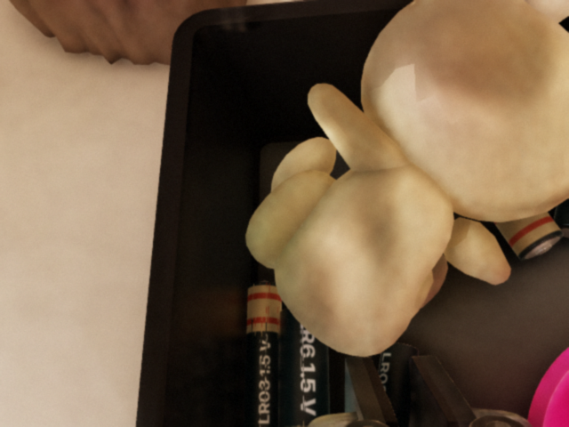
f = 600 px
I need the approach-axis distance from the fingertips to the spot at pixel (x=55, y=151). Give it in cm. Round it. 7 centimeters.
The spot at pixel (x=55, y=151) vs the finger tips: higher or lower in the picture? Higher.
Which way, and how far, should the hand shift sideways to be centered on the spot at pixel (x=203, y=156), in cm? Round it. 5 centimeters to the left.
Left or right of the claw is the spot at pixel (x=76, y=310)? Left.
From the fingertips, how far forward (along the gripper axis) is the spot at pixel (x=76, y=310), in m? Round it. 0.04 meters.
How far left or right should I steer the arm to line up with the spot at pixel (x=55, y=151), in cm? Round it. 11 centimeters to the left.
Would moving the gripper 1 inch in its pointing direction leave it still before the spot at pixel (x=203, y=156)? No.
